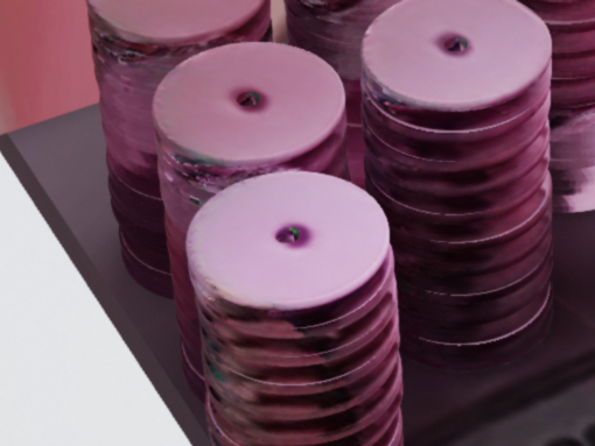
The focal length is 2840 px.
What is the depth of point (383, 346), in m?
1.235
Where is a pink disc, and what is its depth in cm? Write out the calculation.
Position in the image: (281, 86)
Endpoints: (154, 129), (344, 93)
Span in pixels = sqrt((344 - 154)^2 + (129 - 93)^2) = 193 px
True span: about 8.8 cm
Depth = focal length * true span / span in pixels = 2840 * 8.8 / 193 = 129.5 cm
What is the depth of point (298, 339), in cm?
121.3
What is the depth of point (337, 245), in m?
1.216
